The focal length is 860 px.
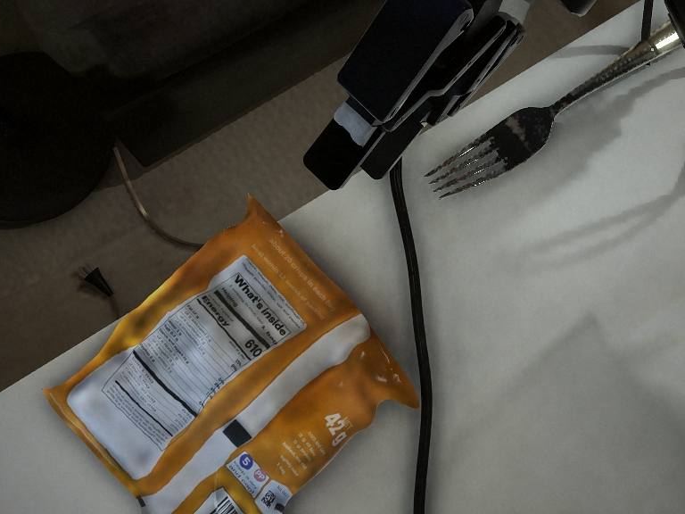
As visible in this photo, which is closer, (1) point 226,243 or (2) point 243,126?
(1) point 226,243

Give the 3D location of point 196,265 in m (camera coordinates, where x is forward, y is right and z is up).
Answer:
(0.454, -0.076, -0.004)

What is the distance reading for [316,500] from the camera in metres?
0.444

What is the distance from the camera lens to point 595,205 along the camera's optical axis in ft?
1.540

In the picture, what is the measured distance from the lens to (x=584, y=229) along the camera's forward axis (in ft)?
1.532

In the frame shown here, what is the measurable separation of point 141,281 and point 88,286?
74mm

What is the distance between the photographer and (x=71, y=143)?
1.239 metres

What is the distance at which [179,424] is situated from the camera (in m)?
0.433

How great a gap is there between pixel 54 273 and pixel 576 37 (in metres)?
0.837

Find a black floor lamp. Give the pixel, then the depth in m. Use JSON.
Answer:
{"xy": [56, 153], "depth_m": 1.236}

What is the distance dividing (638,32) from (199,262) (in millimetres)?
280

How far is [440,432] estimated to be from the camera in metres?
0.449

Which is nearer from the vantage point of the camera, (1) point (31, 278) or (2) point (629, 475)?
(2) point (629, 475)

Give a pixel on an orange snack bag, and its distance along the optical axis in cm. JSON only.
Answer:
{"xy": [230, 385], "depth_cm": 42.2}

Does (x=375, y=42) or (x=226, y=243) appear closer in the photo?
(x=375, y=42)

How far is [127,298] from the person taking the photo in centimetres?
122.5

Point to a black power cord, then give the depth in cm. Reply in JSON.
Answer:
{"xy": [420, 478], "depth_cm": 43.4}

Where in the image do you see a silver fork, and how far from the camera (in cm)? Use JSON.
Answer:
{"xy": [526, 132], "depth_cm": 47.4}

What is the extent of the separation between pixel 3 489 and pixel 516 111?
0.337 meters

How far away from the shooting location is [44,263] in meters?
1.238

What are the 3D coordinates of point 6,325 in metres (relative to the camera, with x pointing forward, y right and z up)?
(1.223, -0.466, -0.095)
